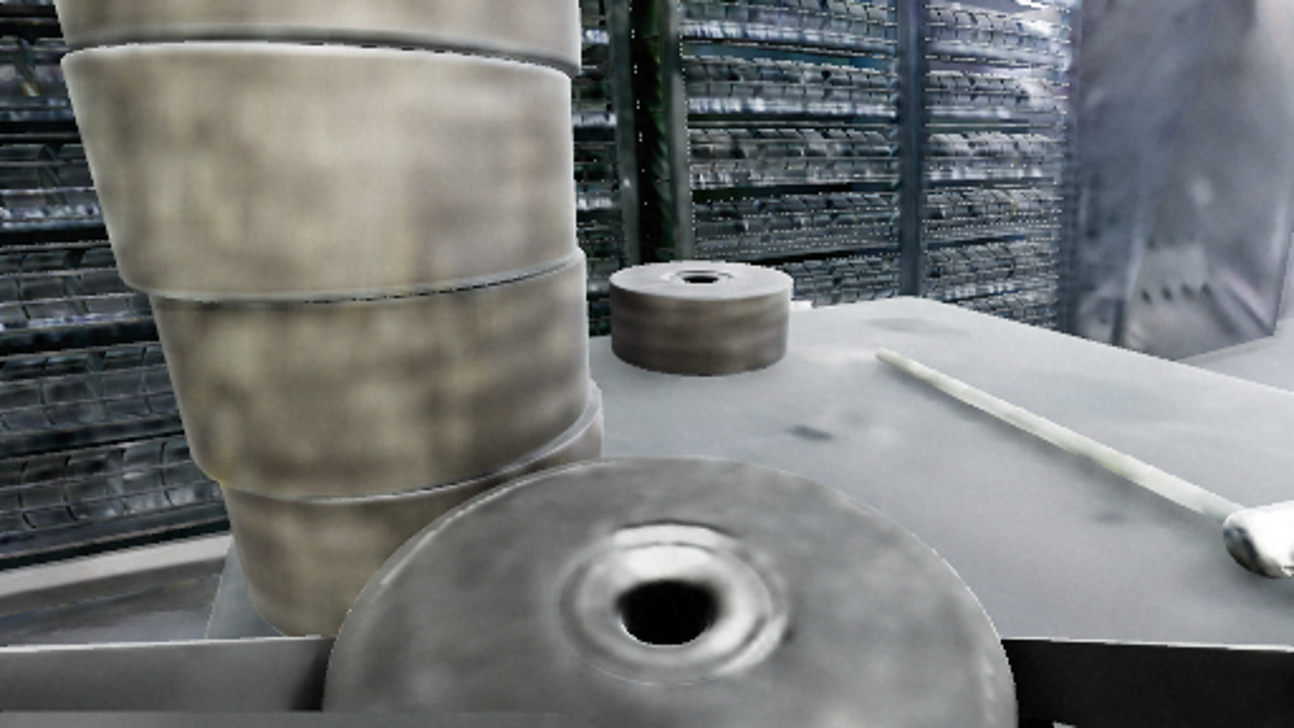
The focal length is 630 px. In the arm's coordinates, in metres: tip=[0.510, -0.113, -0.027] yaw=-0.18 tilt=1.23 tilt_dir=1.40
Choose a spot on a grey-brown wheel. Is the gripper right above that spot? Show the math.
Grey-brown wheel: at (294, 405)
Spot straight below the gripper: below the picture
Error right in the picture ≈ -0.068 m
Error up in the picture ≈ 0.026 m
Picture right, in the arm's axes = (cos(yaw), sin(yaw)) = (cos(-0.18), sin(-0.18)) = (0.984, -0.179)
Picture up, in the arm's axes = (-sin(yaw), cos(yaw)) = (0.179, 0.984)
Move = error right × picture right + error up × picture up = -0.068 × (0.984, -0.179) + 0.026 × (0.179, 0.984) = (-0.062, 0.038) m
New position = tip + move = (0.510, -0.113) + (-0.062, 0.038) = (0.448, -0.075) m
Distance to move = √((-0.062)² + 0.038²) = 0.073 m
Lined up (within 0.02 m)? 0.073 ≥ 0.02, so no
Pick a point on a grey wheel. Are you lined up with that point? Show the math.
Grey wheel: at (650, 317)
Spot straight below the gripper: below the picture
Error right in the picture ≈ -0.001 m
Error up in the picture ≈ 0.216 m
Picture right, in the arm's axes = (cos(yaw), sin(yaw)) = (cos(-0.18), sin(-0.18)) = (0.984, -0.179)
Picture up, in the arm's axes = (-sin(yaw), cos(yaw)) = (0.179, 0.984)
Move = error right × picture right + error up × picture up = -0.001 × (0.984, -0.179) + 0.216 × (0.179, 0.984) = (0.038, 0.213) m
New position = tip + move = (0.510, -0.113) + (0.038, 0.213) = (0.548, 0.100) m
Distance to move = √(0.038² + 0.213²) = 0.216 m
Lined up (within 0.02 m)? 0.216 ≥ 0.02, so no
